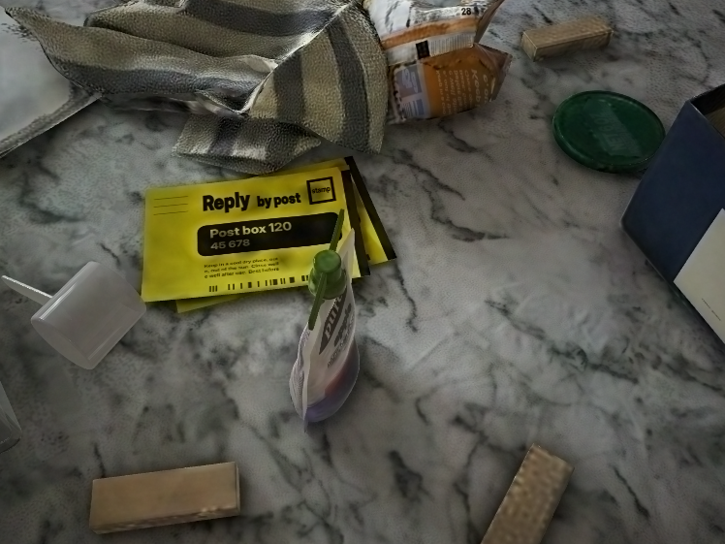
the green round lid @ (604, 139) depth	21 inches
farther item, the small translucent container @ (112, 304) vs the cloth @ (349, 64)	the cloth
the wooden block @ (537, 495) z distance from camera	15 inches
